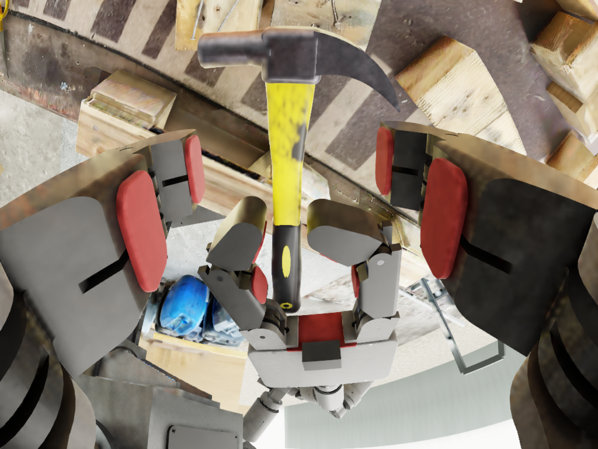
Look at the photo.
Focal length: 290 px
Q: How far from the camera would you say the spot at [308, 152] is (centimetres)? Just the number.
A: 40.2
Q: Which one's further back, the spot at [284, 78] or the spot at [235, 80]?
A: spot at [235, 80]
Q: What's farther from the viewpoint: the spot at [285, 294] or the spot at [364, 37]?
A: spot at [285, 294]
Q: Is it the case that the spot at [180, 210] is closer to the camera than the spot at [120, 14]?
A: yes
